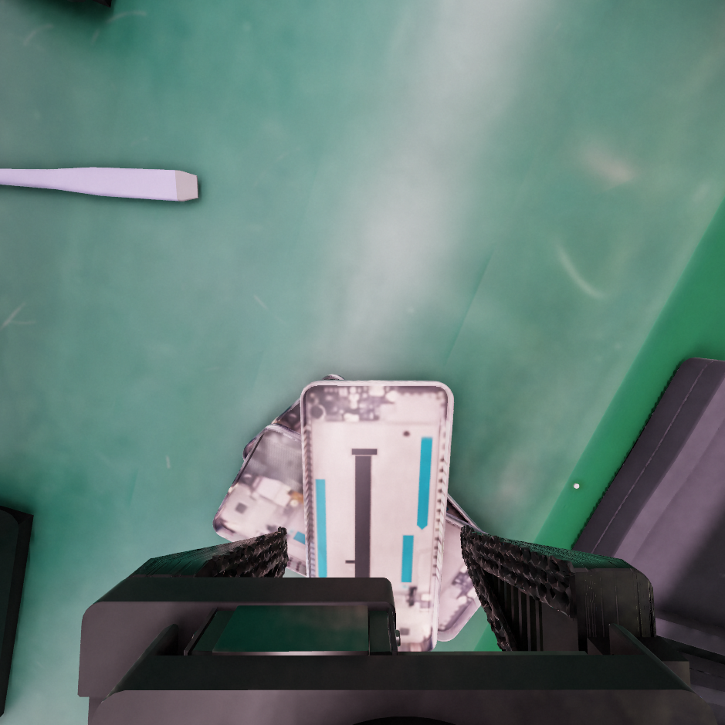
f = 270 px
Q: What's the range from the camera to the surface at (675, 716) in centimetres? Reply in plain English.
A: I'd say 4.2cm.
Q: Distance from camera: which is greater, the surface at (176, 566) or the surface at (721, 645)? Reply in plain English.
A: the surface at (721, 645)
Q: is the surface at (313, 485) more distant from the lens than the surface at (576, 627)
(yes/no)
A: yes
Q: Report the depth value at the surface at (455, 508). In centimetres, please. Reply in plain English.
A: About 16.4cm from the camera.
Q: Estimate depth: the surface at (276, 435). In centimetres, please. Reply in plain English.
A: Depth: 14.8cm.
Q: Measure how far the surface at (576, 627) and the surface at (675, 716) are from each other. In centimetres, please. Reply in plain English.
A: 2.9cm or so.
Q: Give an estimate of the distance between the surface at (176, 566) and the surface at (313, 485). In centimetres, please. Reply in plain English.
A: 7.8cm or so.
